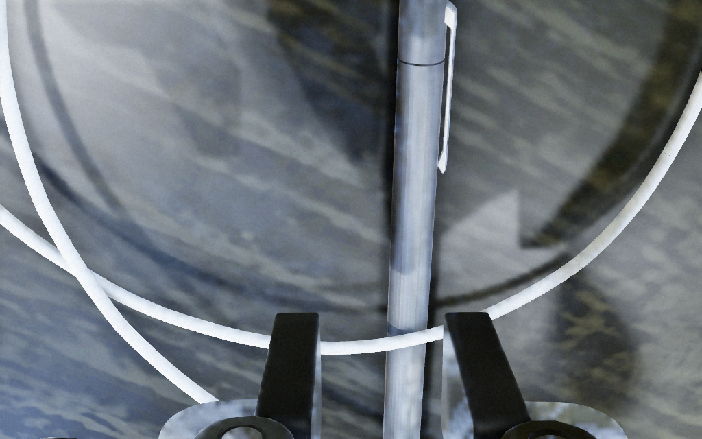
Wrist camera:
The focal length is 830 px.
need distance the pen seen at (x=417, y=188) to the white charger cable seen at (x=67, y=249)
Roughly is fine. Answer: 7cm or so.
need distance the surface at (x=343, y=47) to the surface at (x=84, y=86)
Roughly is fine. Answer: 5cm or so.
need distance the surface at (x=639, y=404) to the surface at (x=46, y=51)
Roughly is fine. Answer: 15cm or so.
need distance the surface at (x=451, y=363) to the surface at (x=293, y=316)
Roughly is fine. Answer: 3cm or so.
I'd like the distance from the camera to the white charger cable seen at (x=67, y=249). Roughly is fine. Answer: 16cm.
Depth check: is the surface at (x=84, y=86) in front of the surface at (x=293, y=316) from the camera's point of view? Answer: nope
